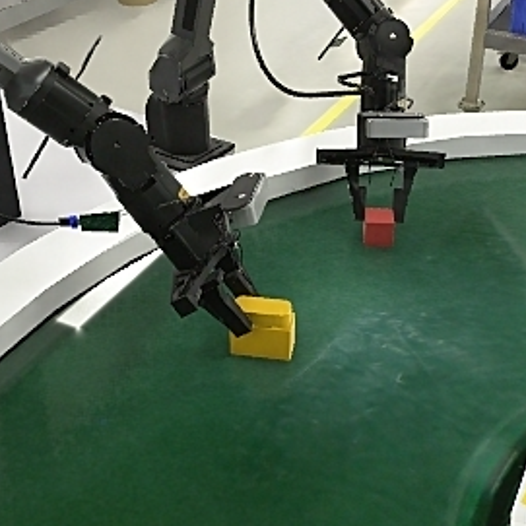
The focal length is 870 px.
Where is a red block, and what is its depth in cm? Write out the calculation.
Location: (375, 230)
Opposite edges: (378, 208), (378, 246)
Span in pixels = 246 - 208 = 38 px
Real span ≈ 4.8 cm
Distance from the camera = focal length · real span / span in pixels = 870 · 4.8 / 38 = 109.9 cm
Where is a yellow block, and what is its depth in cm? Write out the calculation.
Location: (274, 327)
Opposite edges: (259, 357), (266, 299)
Span in pixels = √((266 - 259)² + (357 - 299)²) = 58 px
Real span ≈ 6.1 cm
Distance from the camera = focal length · real span / span in pixels = 870 · 6.1 / 58 = 91.5 cm
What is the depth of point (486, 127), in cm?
132.0
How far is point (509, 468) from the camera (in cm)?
78.1
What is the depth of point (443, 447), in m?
0.801
